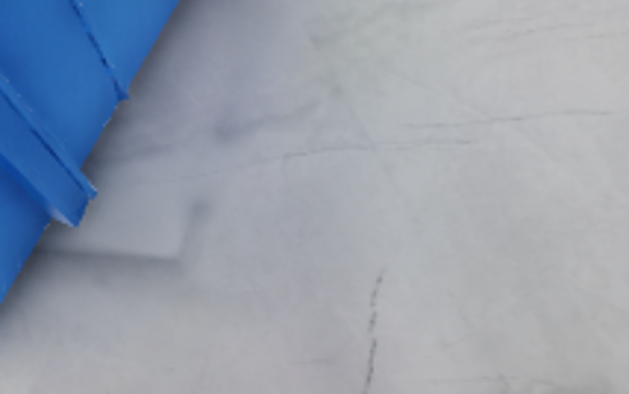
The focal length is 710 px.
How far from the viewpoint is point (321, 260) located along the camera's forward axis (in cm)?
23.7

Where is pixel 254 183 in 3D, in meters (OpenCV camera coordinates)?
(-0.022, -0.004, 0.249)

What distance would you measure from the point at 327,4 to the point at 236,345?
129 millimetres

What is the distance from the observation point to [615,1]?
26.8cm

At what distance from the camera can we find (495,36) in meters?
0.266

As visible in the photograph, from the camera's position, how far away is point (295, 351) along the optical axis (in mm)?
225

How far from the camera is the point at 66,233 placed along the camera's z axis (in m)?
0.245

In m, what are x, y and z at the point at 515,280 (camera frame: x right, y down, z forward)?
(0.057, 0.026, 0.231)

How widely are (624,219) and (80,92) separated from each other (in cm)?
17.2

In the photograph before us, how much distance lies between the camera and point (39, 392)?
8.74 inches

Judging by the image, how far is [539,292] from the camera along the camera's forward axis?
0.753 ft

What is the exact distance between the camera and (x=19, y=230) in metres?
0.229

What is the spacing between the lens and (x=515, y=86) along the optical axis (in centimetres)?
25.8

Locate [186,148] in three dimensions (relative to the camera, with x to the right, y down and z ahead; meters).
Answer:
(-0.046, -0.017, 0.256)
